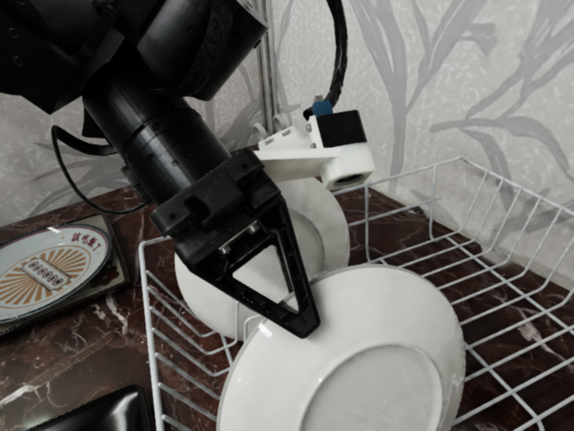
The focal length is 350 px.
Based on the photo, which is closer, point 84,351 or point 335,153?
point 335,153

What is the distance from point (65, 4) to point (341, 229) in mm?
310

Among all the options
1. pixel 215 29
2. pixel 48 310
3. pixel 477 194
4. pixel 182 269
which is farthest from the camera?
pixel 477 194

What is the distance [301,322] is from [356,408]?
0.077m

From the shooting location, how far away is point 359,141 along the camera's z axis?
0.235m

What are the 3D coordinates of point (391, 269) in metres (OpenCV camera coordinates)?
(0.072, 0.037, 0.244)

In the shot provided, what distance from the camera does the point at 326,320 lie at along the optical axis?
0.720ft

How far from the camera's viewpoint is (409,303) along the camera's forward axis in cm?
24.0

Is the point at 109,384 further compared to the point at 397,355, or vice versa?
the point at 109,384

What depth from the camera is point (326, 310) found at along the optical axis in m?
0.220

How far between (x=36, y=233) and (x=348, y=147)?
549 mm

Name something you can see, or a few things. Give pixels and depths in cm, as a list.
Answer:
- white wire dish rack (467,346): 35.6 cm
- decorative plate (49,254): 53.8 cm

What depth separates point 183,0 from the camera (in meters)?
0.187

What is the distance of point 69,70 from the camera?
0.189 metres

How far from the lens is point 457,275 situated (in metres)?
0.475

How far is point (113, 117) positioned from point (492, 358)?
416mm

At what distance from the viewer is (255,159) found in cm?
19.0

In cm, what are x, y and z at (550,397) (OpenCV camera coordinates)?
(25.1, 17.3, 33.7)
